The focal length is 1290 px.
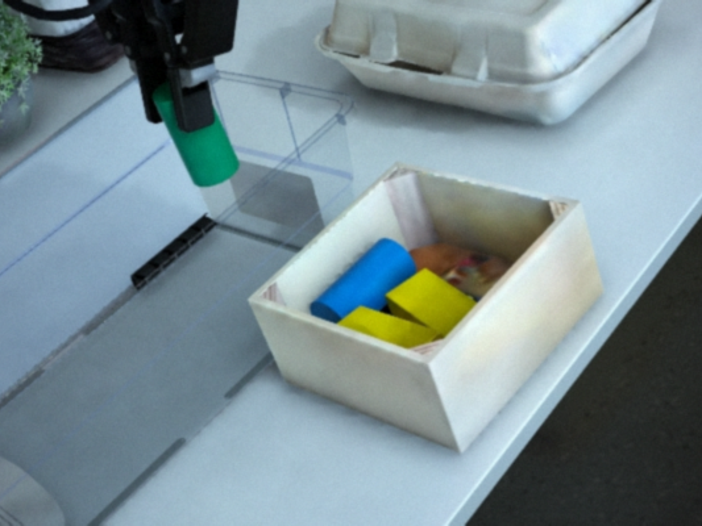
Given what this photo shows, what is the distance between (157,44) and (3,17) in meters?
0.379

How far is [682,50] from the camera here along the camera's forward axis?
0.877 meters

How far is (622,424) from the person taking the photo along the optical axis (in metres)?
1.635

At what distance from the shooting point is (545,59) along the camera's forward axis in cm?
81.4

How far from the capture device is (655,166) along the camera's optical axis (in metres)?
0.782

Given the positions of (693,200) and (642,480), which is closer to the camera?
(693,200)

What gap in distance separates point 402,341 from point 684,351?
1.116 metres

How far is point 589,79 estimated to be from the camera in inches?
33.18

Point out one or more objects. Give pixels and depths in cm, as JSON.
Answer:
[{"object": "wooden box", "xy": [416, 211], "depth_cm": 76.1}]

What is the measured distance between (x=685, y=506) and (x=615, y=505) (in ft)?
0.271

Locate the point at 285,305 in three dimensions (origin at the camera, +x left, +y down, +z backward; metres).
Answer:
(0.036, 0.024, -0.710)

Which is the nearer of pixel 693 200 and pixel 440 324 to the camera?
pixel 440 324

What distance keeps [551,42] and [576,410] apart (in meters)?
0.942

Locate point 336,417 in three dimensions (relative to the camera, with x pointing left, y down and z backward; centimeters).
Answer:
(0.8, 8.3, -69.4)

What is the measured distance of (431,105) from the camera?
926 millimetres

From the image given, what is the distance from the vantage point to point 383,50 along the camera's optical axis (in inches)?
35.85

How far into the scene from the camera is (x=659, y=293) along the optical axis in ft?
5.931

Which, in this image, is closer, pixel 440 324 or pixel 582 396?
pixel 440 324
